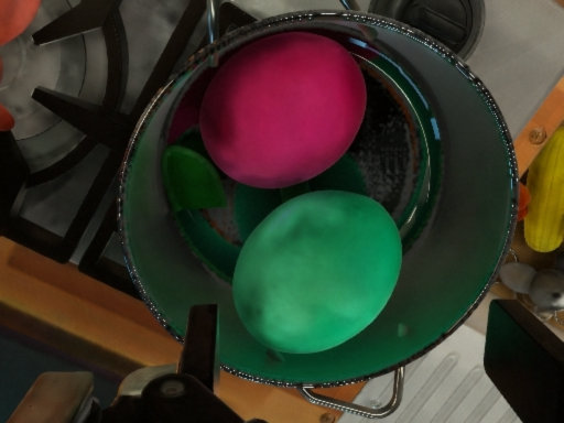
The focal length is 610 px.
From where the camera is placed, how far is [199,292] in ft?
0.78

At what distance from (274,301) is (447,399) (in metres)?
0.19

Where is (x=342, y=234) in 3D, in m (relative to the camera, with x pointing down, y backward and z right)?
(0.008, -0.203, 0.020)

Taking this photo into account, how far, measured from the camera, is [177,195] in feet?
0.77

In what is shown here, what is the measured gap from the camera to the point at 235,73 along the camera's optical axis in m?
0.20

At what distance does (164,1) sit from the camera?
0.25 meters

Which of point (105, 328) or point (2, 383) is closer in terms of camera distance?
point (2, 383)

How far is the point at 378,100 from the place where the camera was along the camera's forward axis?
245 millimetres

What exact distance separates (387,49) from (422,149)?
1.81 inches

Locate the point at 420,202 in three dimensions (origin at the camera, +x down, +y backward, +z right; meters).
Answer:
(-0.004, -0.259, 0.059)

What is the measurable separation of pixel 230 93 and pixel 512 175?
9.6cm

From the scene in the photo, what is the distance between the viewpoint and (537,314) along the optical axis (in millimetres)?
425

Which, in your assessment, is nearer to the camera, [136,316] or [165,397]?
[165,397]

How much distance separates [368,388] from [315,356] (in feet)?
0.41

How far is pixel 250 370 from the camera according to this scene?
0.711ft

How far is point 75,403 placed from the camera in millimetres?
100

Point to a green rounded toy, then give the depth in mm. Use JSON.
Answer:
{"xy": [289, 294], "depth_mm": 200}

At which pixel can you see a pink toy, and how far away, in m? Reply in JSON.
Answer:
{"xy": [284, 114], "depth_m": 0.202}

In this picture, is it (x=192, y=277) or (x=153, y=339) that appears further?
(x=153, y=339)
